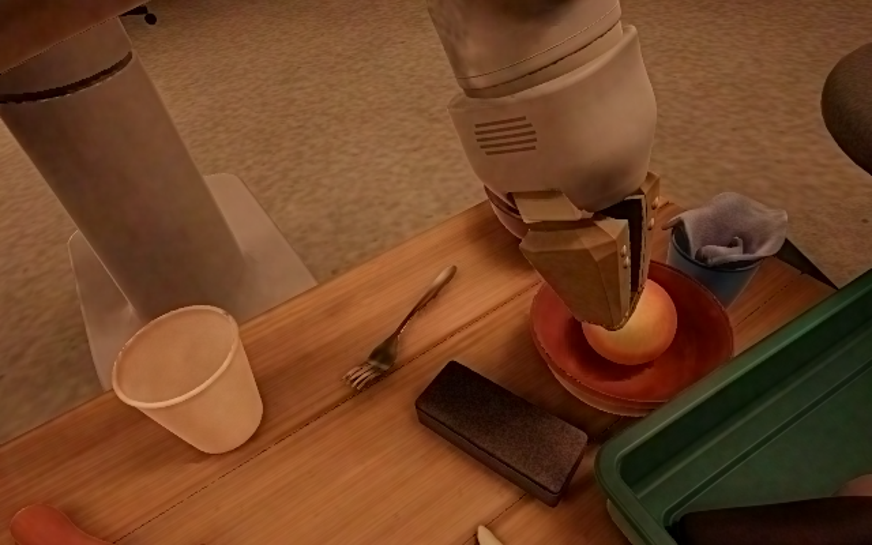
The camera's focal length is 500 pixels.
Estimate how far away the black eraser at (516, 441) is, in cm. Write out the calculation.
Actual size ≈ 12.5 cm
Endpoints: (424, 390), (574, 473)
Size in pixels = √((574 - 424)² + (473 - 390)²) = 171 px
Depth = focal length × actual size / size in pixels = 500 × 12.5 / 171 = 36.5 cm
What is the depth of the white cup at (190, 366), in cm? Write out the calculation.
Actual size ≈ 11.5 cm
Endpoints: (136, 332), (262, 412)
Size in pixels = √((262 - 136)² + (412 - 332)²) = 149 px
Depth = focal length × actual size / size in pixels = 500 × 11.5 / 149 = 38.6 cm
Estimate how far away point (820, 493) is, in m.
0.338
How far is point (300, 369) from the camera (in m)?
0.457
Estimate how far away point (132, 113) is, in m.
0.562
